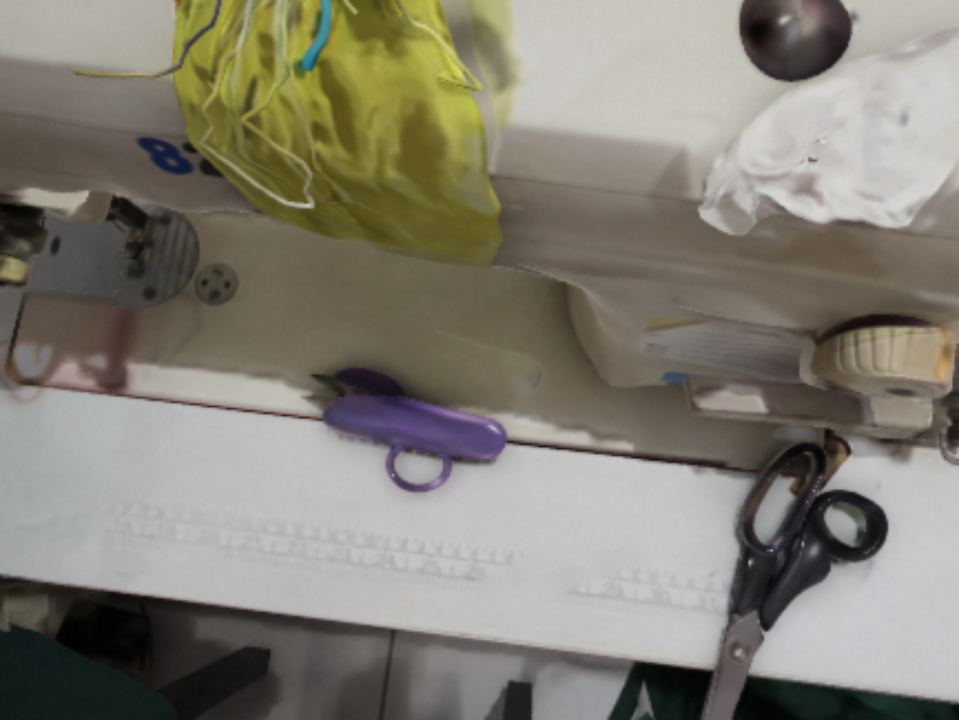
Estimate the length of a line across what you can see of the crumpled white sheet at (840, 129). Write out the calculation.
Physical size ≈ 3.8 cm
Opposite edges: (822, 75), (873, 223)
Apparent size = √((873 − 822)² + (223 − 75)²) = 157 px
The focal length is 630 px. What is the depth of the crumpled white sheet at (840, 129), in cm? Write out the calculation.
Distance from the camera = focal length × physical size ÷ apparent size = 630 × 3.8 ÷ 157 = 15.2 cm
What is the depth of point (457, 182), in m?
0.17
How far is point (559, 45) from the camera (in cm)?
16.5
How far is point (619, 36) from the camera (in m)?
0.17
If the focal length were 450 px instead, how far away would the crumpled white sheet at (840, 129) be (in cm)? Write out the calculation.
Distance from the camera = focal length × physical size ÷ apparent size = 450 × 3.8 ÷ 157 = 10.9 cm
